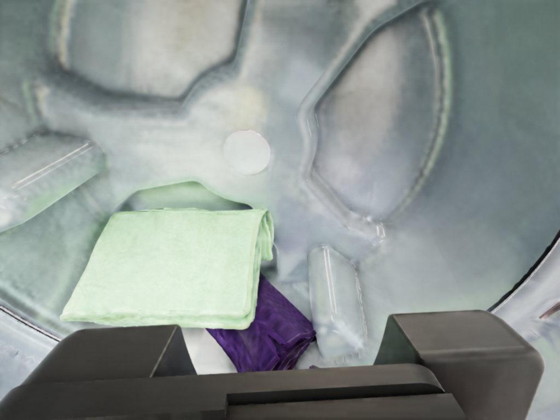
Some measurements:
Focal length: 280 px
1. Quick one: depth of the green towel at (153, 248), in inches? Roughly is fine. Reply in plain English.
From the viewpoint of this photo, the green towel at (153, 248) is 7 inches away.
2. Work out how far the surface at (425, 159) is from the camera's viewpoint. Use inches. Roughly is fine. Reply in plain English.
The surface at (425, 159) sits 7 inches from the camera.
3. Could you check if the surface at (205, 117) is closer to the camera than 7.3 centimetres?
nope
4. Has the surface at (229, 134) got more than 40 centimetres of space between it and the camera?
nope
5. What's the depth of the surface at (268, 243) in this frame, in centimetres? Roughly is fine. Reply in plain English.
The surface at (268, 243) sits 17 centimetres from the camera.
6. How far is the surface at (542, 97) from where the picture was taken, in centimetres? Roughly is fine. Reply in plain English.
From where the picture was taken, the surface at (542, 97) is about 9 centimetres away.
